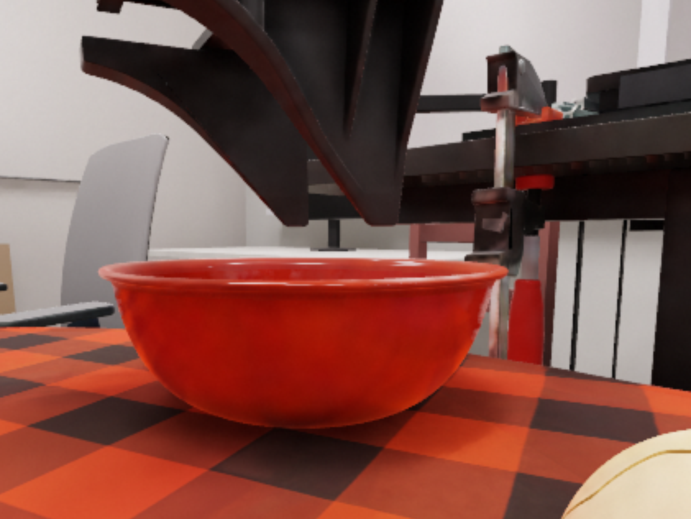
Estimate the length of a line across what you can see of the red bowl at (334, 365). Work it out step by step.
True size ≈ 11.7 cm
Edge pixels: (133, 343), (472, 343)
Size in pixels = 472 - 133 = 339 px
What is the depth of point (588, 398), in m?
0.231
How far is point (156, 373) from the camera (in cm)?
19.5
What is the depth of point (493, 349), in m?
0.318
